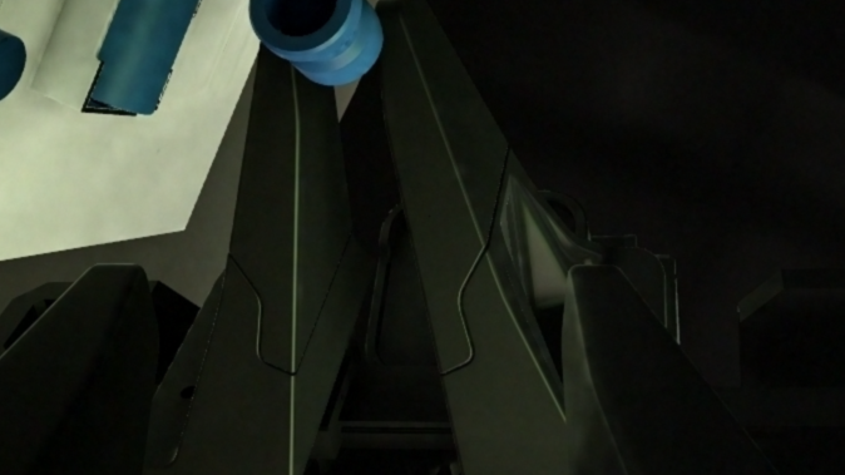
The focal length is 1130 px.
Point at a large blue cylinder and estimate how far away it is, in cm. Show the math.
Pixel: (148, 25)
Opposite edges: (115, 10), (184, 38)
Size in pixels = sqrt((184 - 115)^2 + (38 - 10)^2) = 74 px
Physical size ≈ 2.5 cm
Depth = focal length * physical size / size in pixels = 1130 * 2.5 / 74 = 38.2 cm
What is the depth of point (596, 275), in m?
0.092
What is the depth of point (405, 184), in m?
0.159
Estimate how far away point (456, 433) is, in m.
0.164
